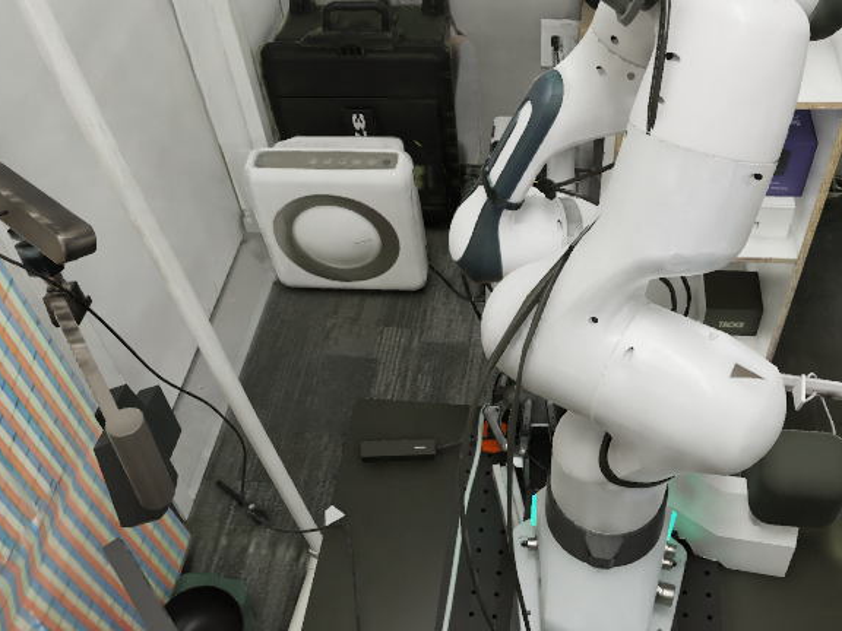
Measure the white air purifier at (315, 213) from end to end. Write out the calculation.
Actual size ≈ 42.7 cm
Opposite edges: (254, 213), (422, 213)
Size in the image = 422 − 254 = 168 px
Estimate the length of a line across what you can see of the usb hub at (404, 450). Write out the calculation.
Actual size ≈ 9.3 cm
Opposite edges: (361, 452), (435, 449)
Size in the image = √((435 − 361)² + (452 − 449)²) = 74 px
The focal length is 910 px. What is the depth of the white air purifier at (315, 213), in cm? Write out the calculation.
Depth = focal length × actual size / size in the image = 910 × 42.7 / 168 = 231.3 cm
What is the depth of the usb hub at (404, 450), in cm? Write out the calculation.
Depth = focal length × actual size / size in the image = 910 × 9.3 / 74 = 114.4 cm
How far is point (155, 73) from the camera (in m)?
2.115
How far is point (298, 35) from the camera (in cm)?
238.2
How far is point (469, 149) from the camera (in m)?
2.800
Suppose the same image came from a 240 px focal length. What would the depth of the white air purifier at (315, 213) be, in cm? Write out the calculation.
Depth = focal length × actual size / size in the image = 240 × 42.7 / 168 = 61.0 cm
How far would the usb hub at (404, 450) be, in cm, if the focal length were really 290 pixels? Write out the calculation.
Depth = focal length × actual size / size in the image = 290 × 9.3 / 74 = 36.4 cm
